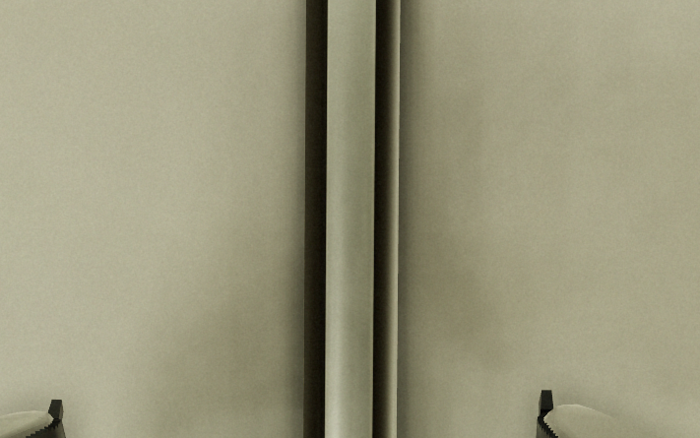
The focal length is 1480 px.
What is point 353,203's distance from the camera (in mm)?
122

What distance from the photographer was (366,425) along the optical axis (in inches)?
4.83

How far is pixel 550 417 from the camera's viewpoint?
105mm

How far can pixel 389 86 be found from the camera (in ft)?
0.407

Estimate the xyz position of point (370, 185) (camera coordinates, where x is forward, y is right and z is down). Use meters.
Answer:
(0.122, 0.002, -0.003)

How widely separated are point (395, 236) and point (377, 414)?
0.60 inches

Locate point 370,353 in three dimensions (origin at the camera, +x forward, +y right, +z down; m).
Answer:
(0.123, 0.002, 0.011)

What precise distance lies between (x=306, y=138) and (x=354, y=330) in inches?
0.67

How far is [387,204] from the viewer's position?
0.124 meters

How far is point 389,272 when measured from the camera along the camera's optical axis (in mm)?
125

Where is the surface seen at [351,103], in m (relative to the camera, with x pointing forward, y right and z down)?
(0.122, 0.000, -0.010)

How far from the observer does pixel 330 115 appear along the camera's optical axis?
12.2 centimetres

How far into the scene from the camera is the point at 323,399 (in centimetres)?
12.3

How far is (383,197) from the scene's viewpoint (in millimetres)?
124
